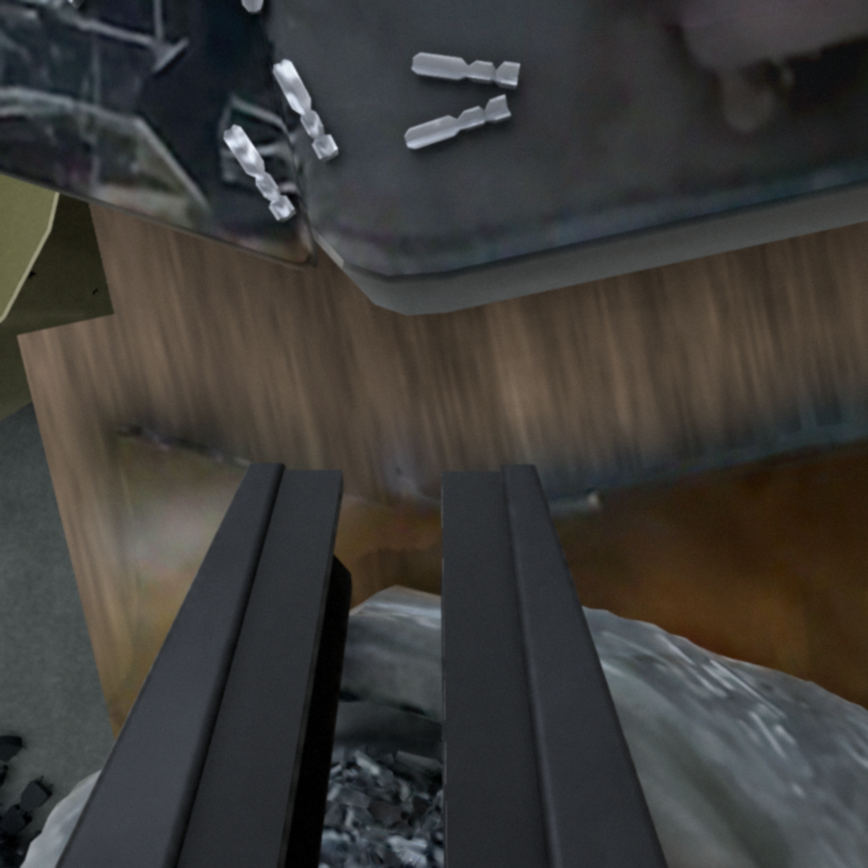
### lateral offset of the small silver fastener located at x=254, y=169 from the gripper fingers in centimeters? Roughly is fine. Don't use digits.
two centimetres left

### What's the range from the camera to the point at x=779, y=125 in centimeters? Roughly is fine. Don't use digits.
twelve centimetres

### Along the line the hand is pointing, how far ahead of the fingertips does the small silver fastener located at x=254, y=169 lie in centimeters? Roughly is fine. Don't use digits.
five centimetres

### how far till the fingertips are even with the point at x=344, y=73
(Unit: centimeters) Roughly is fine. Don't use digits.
six centimetres

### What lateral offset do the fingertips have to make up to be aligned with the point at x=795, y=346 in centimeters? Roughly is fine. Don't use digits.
nine centimetres right

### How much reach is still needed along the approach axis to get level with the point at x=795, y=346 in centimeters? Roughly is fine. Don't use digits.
nine centimetres

